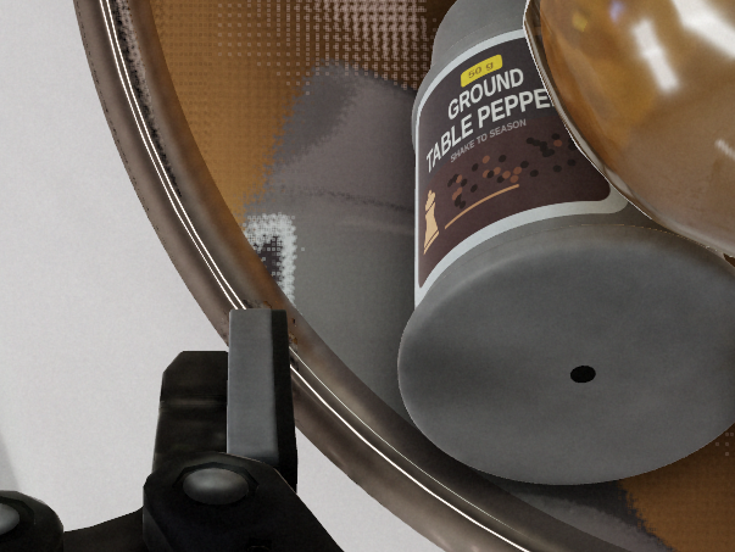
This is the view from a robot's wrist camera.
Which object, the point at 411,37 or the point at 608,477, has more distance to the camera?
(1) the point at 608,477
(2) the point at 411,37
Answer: 2
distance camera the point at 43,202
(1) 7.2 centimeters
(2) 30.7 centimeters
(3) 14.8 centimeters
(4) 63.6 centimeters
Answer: 2
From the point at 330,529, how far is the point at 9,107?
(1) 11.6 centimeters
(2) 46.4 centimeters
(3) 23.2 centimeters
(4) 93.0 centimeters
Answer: 1
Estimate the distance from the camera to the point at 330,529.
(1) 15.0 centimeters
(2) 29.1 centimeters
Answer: 2
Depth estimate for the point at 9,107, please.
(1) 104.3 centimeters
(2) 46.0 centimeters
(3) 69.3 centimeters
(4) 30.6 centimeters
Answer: 4
